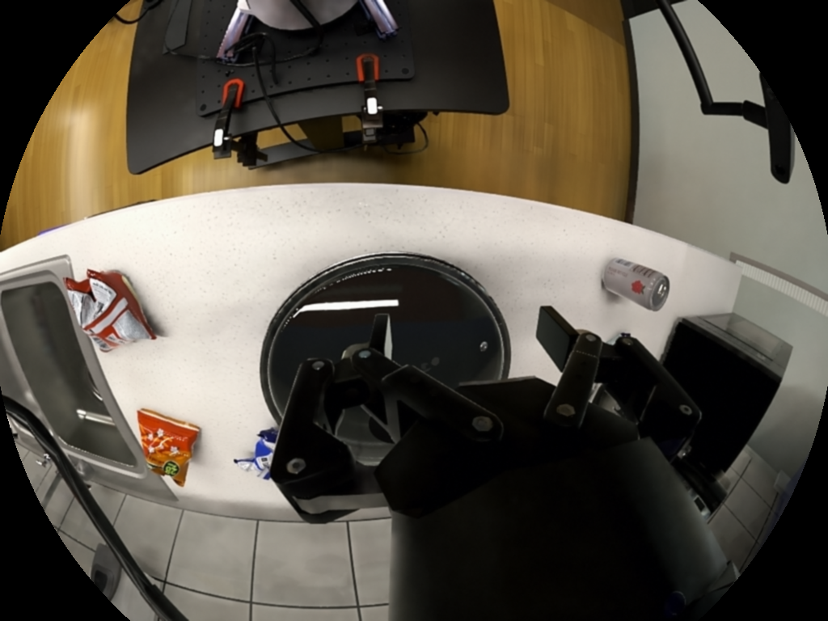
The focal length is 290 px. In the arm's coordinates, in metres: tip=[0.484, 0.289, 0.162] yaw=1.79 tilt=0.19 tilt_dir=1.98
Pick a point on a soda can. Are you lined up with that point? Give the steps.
Soda can: pixel (627, 275)
Where the gripper would land: (423, 273)
Error right in the image ~ 0.311 m
Error up in the image ~ -0.029 m
Image right, in the arm's axes = (cos(yaw), sin(yaw)) = (cos(1.79), sin(1.79)) = (-0.217, 0.976)
Image up, in the arm's axes = (-sin(yaw), cos(yaw)) = (-0.976, -0.217)
Move = error right * image right + error up * image up = 0.311 * (-0.217, 0.976) + (-0.029) * (-0.976, -0.217) = (-0.039, 0.310) m
Goal = tip + move = (0.484, 0.289) + (-0.039, 0.310) = (0.445, 0.599) m
Length of the move = sqrt((-0.039)**2 + 0.310**2) = 0.312 m
Lined up (within 0.02 m)? 0.312 >= 0.02, so no
